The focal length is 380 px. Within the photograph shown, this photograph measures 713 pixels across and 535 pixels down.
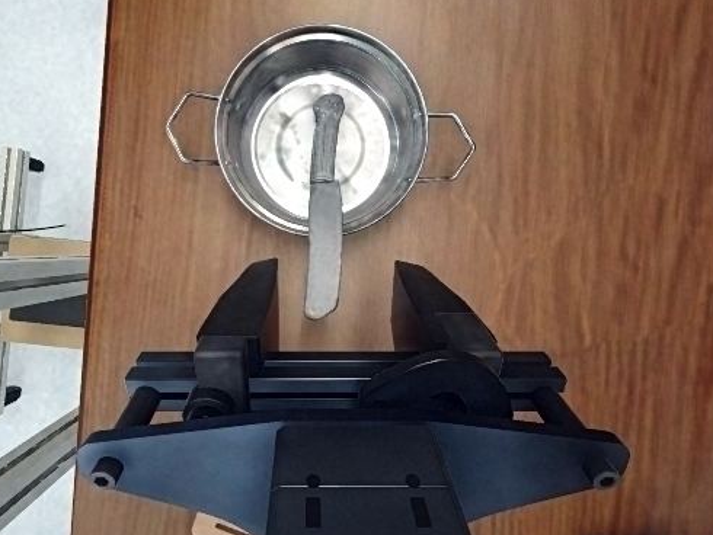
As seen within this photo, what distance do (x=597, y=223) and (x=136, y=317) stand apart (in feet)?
0.839

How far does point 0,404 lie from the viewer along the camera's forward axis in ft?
2.617

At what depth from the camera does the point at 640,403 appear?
22.9cm

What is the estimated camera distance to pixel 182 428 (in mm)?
67

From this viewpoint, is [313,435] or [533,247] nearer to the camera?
[313,435]

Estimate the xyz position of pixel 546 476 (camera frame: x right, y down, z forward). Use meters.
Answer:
(0.035, 0.039, 0.079)

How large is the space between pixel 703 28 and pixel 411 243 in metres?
0.195

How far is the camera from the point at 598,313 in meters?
0.224

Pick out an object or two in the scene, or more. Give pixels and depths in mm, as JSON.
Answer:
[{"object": "silver pot", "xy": [274, 85], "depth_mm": 195}, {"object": "grey knife", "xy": [328, 234], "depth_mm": 171}]

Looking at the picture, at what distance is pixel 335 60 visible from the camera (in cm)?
19.0

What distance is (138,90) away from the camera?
7.50 inches

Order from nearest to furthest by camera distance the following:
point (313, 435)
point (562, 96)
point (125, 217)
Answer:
point (313, 435), point (125, 217), point (562, 96)

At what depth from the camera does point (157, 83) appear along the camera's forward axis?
191 millimetres

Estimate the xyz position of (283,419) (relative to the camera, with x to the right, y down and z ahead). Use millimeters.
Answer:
(-13, 26, 67)

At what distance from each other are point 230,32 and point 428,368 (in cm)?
20.7

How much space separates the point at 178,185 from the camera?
0.642 ft

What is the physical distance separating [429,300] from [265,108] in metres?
0.149

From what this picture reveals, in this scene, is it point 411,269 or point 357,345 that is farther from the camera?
point 357,345
